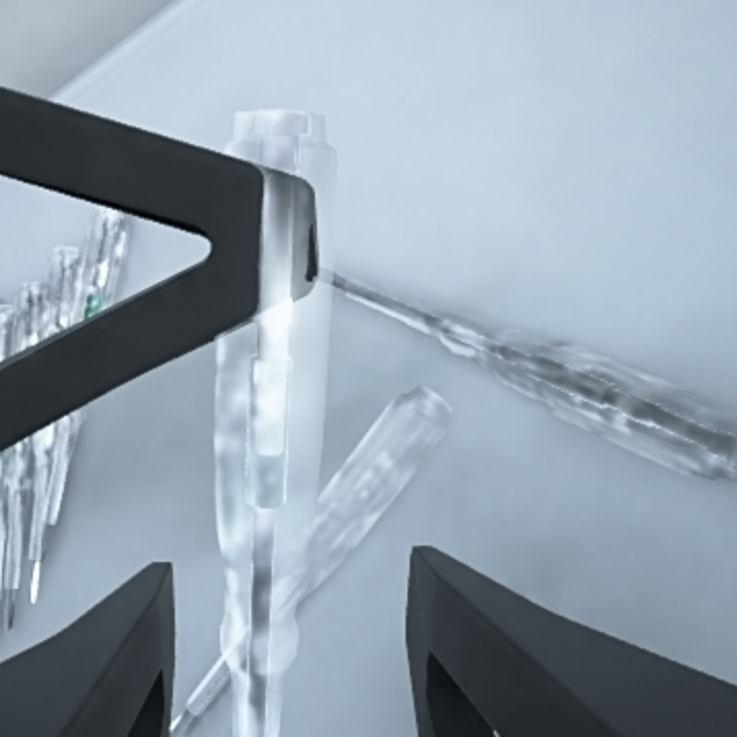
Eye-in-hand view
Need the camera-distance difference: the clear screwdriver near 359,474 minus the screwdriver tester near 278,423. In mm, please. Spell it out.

One hundred thirty-four millimetres.

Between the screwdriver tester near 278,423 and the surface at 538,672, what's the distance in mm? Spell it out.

Sixty-five millimetres.

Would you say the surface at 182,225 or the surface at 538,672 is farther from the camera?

The surface at 182,225.

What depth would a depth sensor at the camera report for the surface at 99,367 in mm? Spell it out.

One hundred twenty-three millimetres.

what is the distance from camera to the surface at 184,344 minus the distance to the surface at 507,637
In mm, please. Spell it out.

Forty-six millimetres.

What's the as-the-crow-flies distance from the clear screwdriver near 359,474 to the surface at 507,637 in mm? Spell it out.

One hundred eighty-five millimetres.

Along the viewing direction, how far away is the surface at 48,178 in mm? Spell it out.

One hundred fifteen millimetres.

